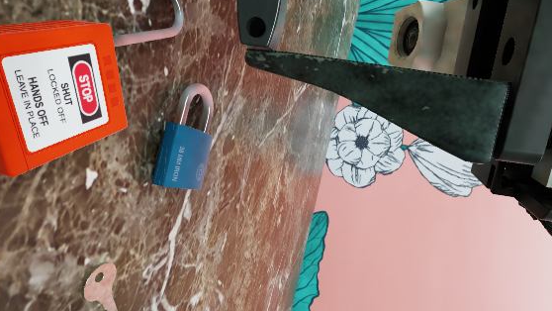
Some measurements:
camera range to the red padlock at x=53, y=74: 0.113 m.
the surface at x=527, y=49/the surface at x=123, y=267 farther from lens: The surface at x=123, y=267.
farther of the surface at x=503, y=52 and the blue padlock at x=184, y=163: The blue padlock at x=184, y=163.
shallower of the surface at x=371, y=157 and the surface at x=131, y=204: The surface at x=131, y=204.
